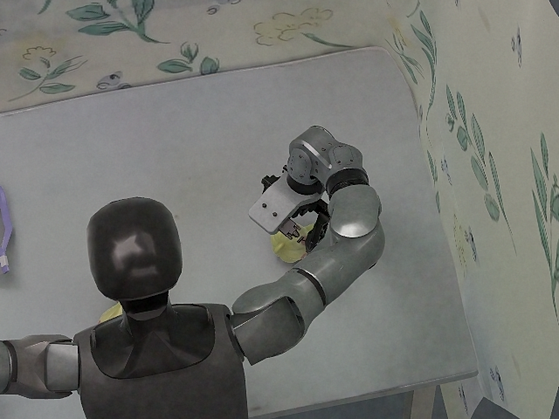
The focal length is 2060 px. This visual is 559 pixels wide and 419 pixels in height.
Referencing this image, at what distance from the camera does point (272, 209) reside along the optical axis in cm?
283.6

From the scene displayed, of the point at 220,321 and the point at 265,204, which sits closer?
the point at 220,321

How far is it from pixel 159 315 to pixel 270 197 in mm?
403

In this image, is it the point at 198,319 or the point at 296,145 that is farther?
the point at 296,145

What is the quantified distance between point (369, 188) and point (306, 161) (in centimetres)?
12.0

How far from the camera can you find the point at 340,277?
2.616m

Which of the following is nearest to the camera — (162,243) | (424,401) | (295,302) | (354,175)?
(162,243)

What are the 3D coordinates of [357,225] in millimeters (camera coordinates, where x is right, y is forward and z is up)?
(101, 2659, -21)

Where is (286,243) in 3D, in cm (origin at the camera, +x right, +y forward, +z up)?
(0.9, 294.4, -4.8)

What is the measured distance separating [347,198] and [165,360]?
0.356 meters

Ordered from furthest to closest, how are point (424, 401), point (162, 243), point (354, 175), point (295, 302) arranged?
1. point (424, 401)
2. point (354, 175)
3. point (295, 302)
4. point (162, 243)

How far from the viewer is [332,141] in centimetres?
279.9

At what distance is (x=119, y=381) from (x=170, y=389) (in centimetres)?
6.5

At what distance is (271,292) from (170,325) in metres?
0.140

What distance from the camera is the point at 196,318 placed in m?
2.549

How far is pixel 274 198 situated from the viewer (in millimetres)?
2840

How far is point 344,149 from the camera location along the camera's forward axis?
277.4cm

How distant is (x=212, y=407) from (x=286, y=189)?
1.335 feet

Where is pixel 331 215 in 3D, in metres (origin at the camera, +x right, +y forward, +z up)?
(0.069, 2.716, -0.007)

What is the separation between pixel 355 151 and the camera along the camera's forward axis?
2.786 m

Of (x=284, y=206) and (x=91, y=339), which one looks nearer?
(x=91, y=339)

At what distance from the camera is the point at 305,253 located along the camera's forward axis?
2954mm

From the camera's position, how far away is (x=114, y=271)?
7.846ft
